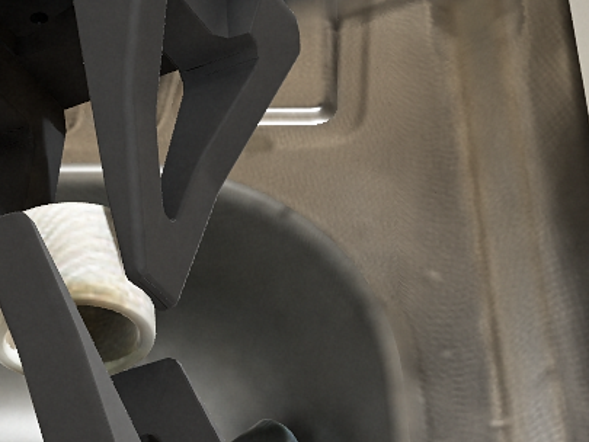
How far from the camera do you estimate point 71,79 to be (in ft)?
1.665

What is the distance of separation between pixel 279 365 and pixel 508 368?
100 mm

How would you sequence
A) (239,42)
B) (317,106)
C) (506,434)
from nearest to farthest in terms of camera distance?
(239,42) < (506,434) < (317,106)

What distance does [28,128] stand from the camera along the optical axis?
49.4cm

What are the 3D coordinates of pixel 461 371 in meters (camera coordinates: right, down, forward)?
(0.050, 0.045, 0.747)

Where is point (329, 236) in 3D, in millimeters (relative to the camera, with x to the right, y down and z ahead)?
(11, 5, 770)

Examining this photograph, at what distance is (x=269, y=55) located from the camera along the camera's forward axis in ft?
1.583

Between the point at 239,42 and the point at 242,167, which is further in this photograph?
the point at 242,167

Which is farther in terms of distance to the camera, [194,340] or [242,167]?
[194,340]

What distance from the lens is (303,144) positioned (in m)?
0.788

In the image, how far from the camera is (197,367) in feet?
2.740

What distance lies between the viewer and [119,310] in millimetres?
432

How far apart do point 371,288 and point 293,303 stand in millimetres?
41

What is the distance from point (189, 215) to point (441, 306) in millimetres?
314

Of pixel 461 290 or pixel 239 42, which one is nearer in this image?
pixel 239 42

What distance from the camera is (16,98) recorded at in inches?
19.39

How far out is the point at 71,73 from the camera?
0.506m

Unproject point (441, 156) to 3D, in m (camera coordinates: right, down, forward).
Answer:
(0.047, -0.021, 0.790)

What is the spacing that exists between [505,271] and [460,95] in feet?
0.231

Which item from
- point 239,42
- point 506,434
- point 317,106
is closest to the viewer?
point 239,42

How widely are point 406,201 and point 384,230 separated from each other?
0.014m

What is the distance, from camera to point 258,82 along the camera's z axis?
18.85 inches

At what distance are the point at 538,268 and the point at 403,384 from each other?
0.056m
